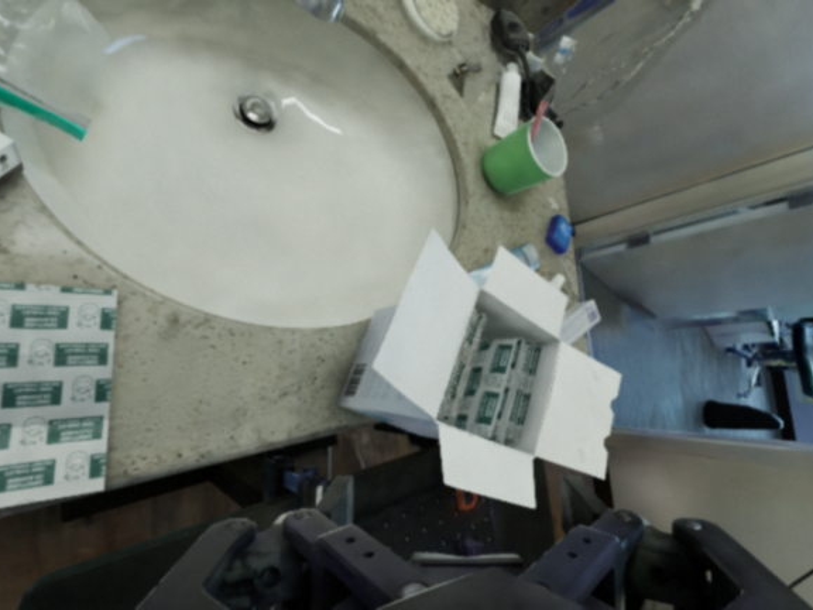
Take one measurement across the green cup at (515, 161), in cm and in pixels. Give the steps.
Real size ≈ 11.0 cm
Edge pixels: (484, 177), (563, 138)
Apparent size = √((563 - 484)² + (177 - 138)²) = 88 px
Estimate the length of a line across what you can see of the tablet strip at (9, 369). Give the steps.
Real size ≈ 13.4 cm
Edge pixels: (0, 508), (15, 283)
Apparent size = √((15 - 0)² + (508 - 283)²) = 225 px
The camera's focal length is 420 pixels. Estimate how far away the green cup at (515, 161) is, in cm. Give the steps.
Depth = focal length × real size / apparent size = 420 × 11.0 / 88 = 52.5 cm
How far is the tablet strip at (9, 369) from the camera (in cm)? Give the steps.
Depth = focal length × real size / apparent size = 420 × 13.4 / 225 = 25.0 cm
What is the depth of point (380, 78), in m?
0.553
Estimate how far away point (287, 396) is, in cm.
36.5
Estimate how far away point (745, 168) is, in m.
1.539
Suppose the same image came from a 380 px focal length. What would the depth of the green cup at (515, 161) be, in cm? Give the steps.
Depth = focal length × real size / apparent size = 380 × 11.0 / 88 = 47.5 cm
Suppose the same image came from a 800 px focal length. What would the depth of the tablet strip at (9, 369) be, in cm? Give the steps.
Depth = focal length × real size / apparent size = 800 × 13.4 / 225 = 47.6 cm
